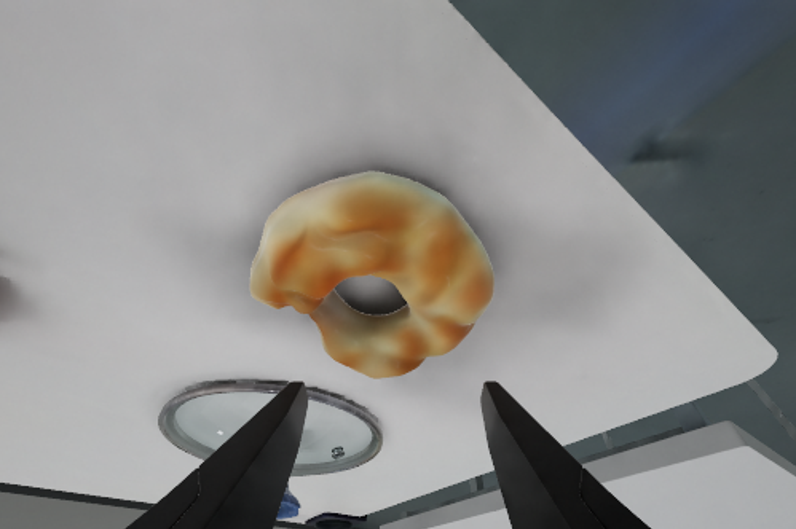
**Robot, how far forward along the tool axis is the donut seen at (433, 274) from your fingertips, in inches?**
Approx. 1.4 inches.

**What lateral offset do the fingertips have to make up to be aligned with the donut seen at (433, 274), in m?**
I'd say 0.014 meters to the right.

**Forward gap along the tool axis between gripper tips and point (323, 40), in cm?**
4.8 centimeters forward.

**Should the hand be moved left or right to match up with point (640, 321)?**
I'm going with right.

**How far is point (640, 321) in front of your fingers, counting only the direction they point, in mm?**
About 68 millimeters.

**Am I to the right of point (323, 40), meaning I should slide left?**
yep

